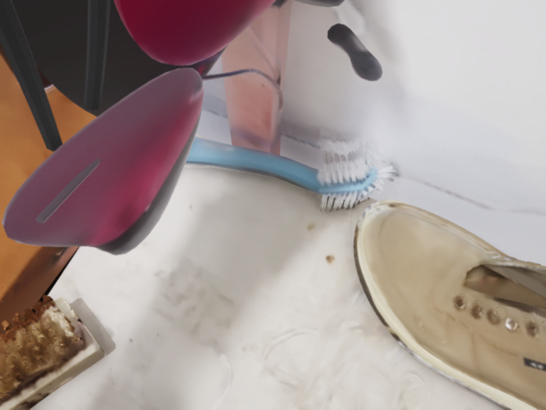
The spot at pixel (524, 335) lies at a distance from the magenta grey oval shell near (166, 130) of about 11.4 in.
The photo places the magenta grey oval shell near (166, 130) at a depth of 11.2 in.
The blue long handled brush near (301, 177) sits 22.1 in from the camera.
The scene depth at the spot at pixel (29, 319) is 18.7 in.
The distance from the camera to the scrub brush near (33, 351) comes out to 18.1 in.
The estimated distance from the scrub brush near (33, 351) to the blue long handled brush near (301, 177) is 10.6 in.
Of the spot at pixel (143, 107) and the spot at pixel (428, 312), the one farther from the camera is the spot at pixel (428, 312).
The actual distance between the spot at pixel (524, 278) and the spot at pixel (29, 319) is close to 15.3 in.
